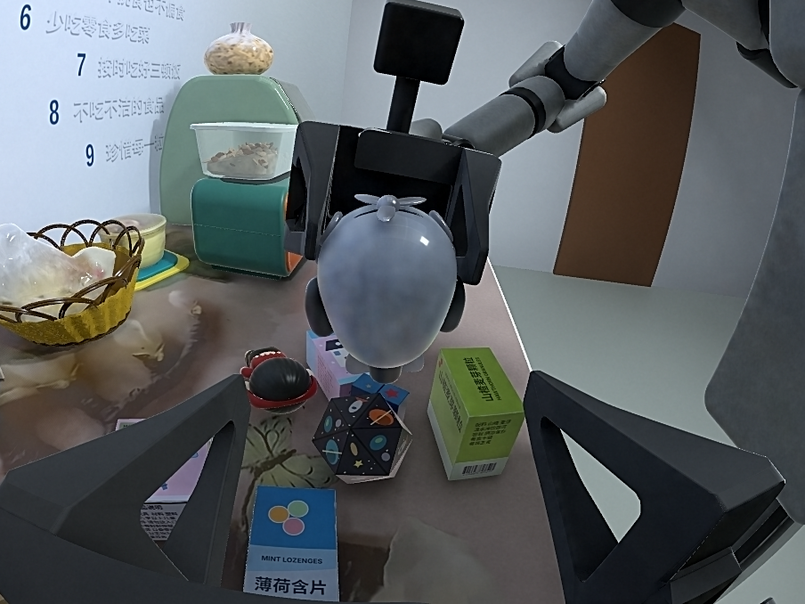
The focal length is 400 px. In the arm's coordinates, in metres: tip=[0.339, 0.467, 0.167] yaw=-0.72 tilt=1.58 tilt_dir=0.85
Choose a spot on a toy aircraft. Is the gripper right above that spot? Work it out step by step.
Toy aircraft: pixel (383, 317)
Going straight down, the gripper lands at: (360, 594)
Gap right in the image: about -0.002 m
Gap up in the image: about 0.018 m
Image right, in the arm's axes = (cos(yaw), sin(yaw)) = (cos(-0.72), sin(-0.72)) = (0.752, -0.659)
Image up, in the arm's axes = (-sin(yaw), cos(yaw)) = (0.659, 0.752)
Move = gap right * image right + gap up * image up = -0.002 * (0.752, -0.659) + 0.018 * (0.659, 0.752) = (0.010, 0.015) m
New position = tip + move = (0.339, 0.467) + (0.010, 0.015) = (0.349, 0.482) m
Distance to move = sqrt(0.010^2 + 0.015^2) = 0.018 m
Lined up (within 0.02 m)? 0.018 < 0.02, so yes
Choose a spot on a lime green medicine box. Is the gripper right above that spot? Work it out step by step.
Lime green medicine box: pixel (469, 428)
Going straight down, the gripper lands at: (360, 594)
Gap right in the image: about 0.067 m
Gap up in the image: about 0.093 m
Image right, in the arm's axes = (cos(yaw), sin(yaw)) = (cos(-0.72), sin(-0.72)) = (0.752, -0.659)
Image up, in the arm's axes = (-sin(yaw), cos(yaw)) = (0.659, 0.752)
Move = gap right * image right + gap up * image up = 0.067 * (0.752, -0.659) + 0.093 * (0.659, 0.752) = (0.112, 0.026) m
New position = tip + move = (0.339, 0.467) + (0.112, 0.026) = (0.451, 0.493) m
Distance to move = sqrt(0.112^2 + 0.026^2) = 0.115 m
Lined up (within 0.02 m)? 0.115 >= 0.02, so no
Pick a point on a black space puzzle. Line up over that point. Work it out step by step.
Black space puzzle: pixel (357, 422)
Going straight down, the gripper lands at: (360, 594)
Gap right in the image: about -0.006 m
Gap up in the image: about 0.093 m
Image right, in the arm's axes = (cos(yaw), sin(yaw)) = (cos(-0.72), sin(-0.72)) = (0.752, -0.659)
Image up, in the arm's axes = (-sin(yaw), cos(yaw)) = (0.659, 0.752)
Move = gap right * image right + gap up * image up = -0.006 * (0.752, -0.659) + 0.093 * (0.659, 0.752) = (0.057, 0.074) m
New position = tip + move = (0.339, 0.467) + (0.057, 0.074) = (0.396, 0.541) m
Distance to move = sqrt(0.057^2 + 0.074^2) = 0.093 m
Already lined up (within 0.02 m)? 0.093 >= 0.02, so no
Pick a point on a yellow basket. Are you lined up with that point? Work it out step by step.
Yellow basket: pixel (102, 320)
Going straight down, the gripper lands at: (360, 594)
Gap right in the image: about -0.282 m
Gap up in the image: about 0.210 m
Image right, in the arm's axes = (cos(yaw), sin(yaw)) = (cos(-0.72), sin(-0.72)) = (0.752, -0.659)
Image up, in the arm's axes = (-sin(yaw), cos(yaw)) = (0.659, 0.752)
Move = gap right * image right + gap up * image up = -0.282 * (0.752, -0.659) + 0.210 * (0.659, 0.752) = (-0.074, 0.344) m
New position = tip + move = (0.339, 0.467) + (-0.074, 0.344) = (0.265, 0.811) m
Distance to move = sqrt((-0.074)^2 + 0.344^2) = 0.352 m
Lined up (within 0.02 m)? 0.352 >= 0.02, so no
